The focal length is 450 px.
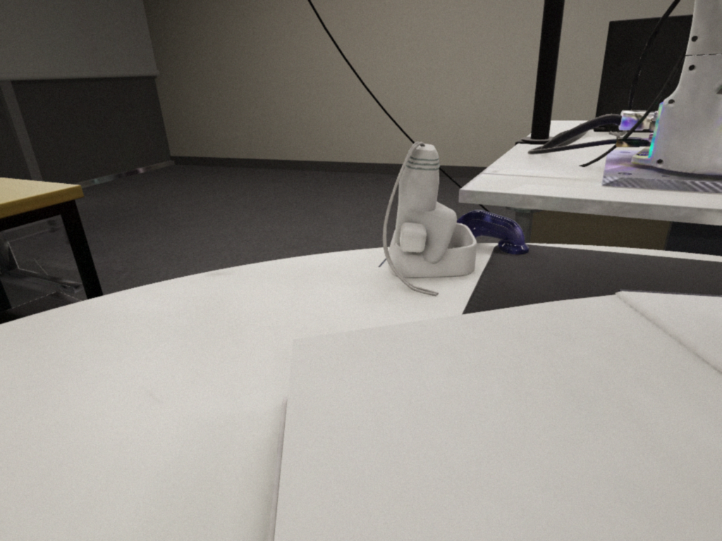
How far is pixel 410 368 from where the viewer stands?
0.223 meters

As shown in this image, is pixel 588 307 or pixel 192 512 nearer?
pixel 192 512

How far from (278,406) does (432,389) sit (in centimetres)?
11.4

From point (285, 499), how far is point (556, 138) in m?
0.784

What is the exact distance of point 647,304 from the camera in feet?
0.828

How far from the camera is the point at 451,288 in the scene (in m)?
0.415

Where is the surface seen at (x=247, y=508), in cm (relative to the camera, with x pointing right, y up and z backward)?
(-5.4, -11.2, -21.4)

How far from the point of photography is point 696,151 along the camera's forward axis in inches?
22.85

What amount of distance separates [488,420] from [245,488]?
0.125 m

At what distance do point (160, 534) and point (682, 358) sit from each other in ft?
0.820

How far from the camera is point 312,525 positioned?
151 millimetres

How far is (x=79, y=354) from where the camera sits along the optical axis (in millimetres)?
345

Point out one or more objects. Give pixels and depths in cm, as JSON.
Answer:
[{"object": "blue clamp", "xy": [499, 229], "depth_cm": 49.3}]

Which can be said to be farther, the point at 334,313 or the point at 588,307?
the point at 334,313

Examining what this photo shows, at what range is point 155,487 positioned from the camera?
0.747 ft

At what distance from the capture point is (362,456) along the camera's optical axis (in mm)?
175

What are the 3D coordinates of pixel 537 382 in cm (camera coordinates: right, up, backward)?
(7.9, -5.0, -20.3)

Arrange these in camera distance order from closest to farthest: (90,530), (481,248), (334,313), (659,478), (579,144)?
1. (659,478)
2. (90,530)
3. (334,313)
4. (481,248)
5. (579,144)
